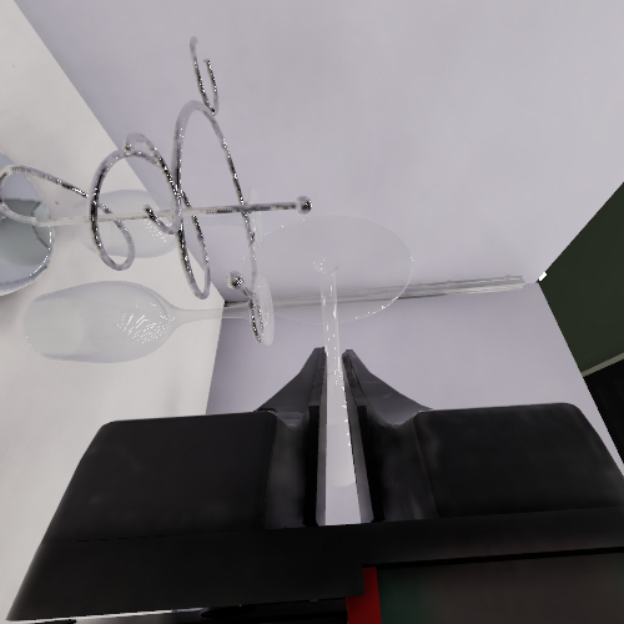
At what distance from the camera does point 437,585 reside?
2.2cm

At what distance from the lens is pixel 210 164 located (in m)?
0.551

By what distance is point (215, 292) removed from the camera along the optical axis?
2.607 feet

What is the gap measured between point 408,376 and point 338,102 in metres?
0.593

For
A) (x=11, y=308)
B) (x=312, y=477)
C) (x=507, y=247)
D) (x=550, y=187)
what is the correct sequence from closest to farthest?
1. (x=312, y=477)
2. (x=11, y=308)
3. (x=550, y=187)
4. (x=507, y=247)

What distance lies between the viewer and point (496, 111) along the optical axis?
1.500 feet

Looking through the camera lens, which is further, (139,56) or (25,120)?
(139,56)

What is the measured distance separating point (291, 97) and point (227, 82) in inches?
3.56

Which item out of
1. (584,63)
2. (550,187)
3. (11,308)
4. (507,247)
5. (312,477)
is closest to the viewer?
(312,477)

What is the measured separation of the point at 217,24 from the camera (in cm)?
40.2

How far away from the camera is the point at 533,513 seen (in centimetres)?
2.3

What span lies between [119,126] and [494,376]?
3.007ft

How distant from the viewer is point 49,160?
38.6 cm

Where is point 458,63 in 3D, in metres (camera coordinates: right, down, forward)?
(0.212, -0.344, 0.413)

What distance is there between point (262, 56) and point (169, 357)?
1.636 feet

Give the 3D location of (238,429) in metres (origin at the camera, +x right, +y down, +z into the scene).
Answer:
(-0.008, 0.014, 0.033)

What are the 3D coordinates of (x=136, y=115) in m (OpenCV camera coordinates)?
(-0.261, -0.293, 0.493)

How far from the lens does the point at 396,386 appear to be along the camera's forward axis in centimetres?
70.6

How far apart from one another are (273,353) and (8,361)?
1.781ft

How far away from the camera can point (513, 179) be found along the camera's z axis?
0.547 meters

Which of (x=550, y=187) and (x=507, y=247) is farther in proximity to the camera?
(x=507, y=247)

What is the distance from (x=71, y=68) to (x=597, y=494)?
2.119 ft

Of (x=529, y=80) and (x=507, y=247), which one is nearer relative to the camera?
(x=529, y=80)
